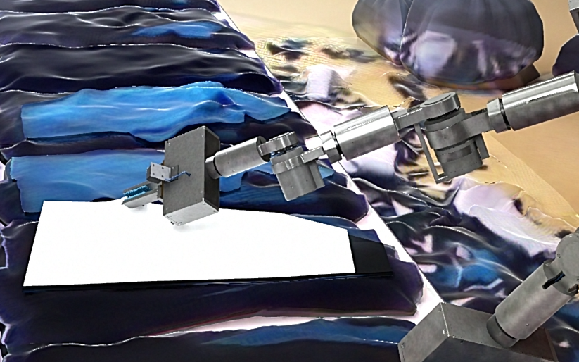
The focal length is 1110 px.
the white paper at (129,242) depth estimate	1.80m.
straight-line distance the white paper at (129,242) to pixel (526,339)	0.81m.
pixel (180,310) vs pixel (254,184) farther	Pixel (254,184).
pixel (39,275)/pixel (526,339) farther from lens	Pixel (39,275).
Euclidean distance pixel (180,310) to pixel (84,286)	0.15m.
depth at pixel (84,286)	1.70m.
viewer distance to pixel (352,348)	1.61m.
